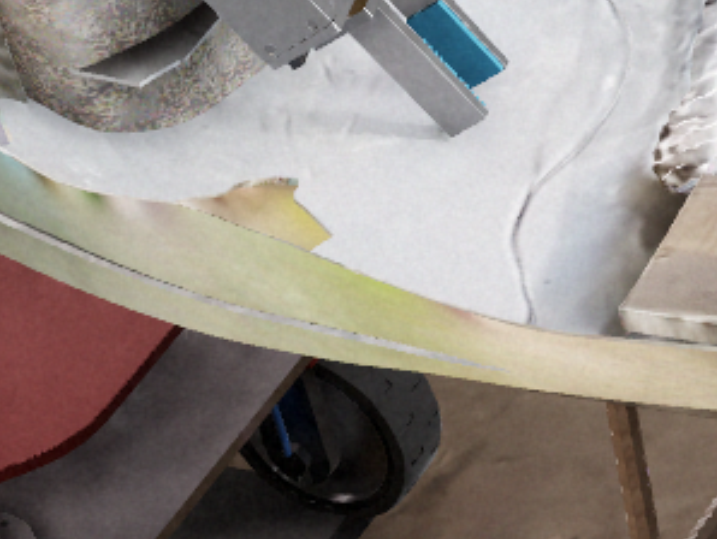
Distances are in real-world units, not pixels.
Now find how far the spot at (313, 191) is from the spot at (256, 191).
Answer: The vector from the spot at (256, 191) to the spot at (313, 191) has a length of 0.16m.
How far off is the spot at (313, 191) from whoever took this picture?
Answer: From the lens, the spot at (313, 191) is about 2.73m away.
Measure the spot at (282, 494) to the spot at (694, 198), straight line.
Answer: A straight line from the spot at (282, 494) to the spot at (694, 198) would be 0.89m long.
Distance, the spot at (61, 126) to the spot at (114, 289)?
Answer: Measured in 3D, the distance from the spot at (61, 126) to the spot at (114, 289) is 0.14m.
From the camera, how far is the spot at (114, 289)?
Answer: The spot at (114, 289) has a depth from the camera of 2.63m.
